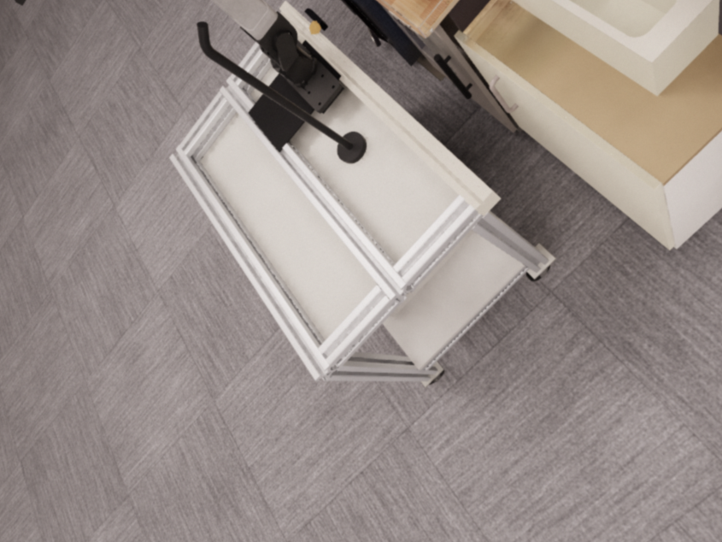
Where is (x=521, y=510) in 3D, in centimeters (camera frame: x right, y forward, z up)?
(36.2, 121.6, -53.9)

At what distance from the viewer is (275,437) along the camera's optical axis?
162.2 cm

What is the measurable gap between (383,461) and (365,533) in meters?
0.19

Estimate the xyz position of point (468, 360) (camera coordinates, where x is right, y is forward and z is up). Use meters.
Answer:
(0.268, 1.344, -0.222)

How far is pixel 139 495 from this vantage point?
188.6 centimetres

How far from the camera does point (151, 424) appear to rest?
6.290ft

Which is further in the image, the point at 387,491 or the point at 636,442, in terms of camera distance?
the point at 387,491

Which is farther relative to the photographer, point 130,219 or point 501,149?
point 130,219

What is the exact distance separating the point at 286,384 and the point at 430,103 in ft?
3.02

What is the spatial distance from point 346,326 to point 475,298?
1.193 feet

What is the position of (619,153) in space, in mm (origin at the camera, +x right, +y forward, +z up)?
(391, 803, 177)

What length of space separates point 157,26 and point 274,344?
1547 mm

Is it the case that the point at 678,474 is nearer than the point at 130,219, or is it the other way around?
the point at 678,474

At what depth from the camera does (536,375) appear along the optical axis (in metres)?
1.25

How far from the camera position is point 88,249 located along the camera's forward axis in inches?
91.16

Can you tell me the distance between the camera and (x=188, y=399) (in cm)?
184.3

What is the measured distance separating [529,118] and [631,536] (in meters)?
0.88

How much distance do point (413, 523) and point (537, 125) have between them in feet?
3.23

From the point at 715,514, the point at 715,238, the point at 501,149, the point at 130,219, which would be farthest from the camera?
the point at 130,219

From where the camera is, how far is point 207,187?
1172 millimetres

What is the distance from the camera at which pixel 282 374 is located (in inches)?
64.93

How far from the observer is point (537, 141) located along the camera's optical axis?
130.5cm

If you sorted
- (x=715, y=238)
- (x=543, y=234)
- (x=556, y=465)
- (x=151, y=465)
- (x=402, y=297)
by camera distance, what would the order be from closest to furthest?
(x=402, y=297), (x=715, y=238), (x=556, y=465), (x=543, y=234), (x=151, y=465)
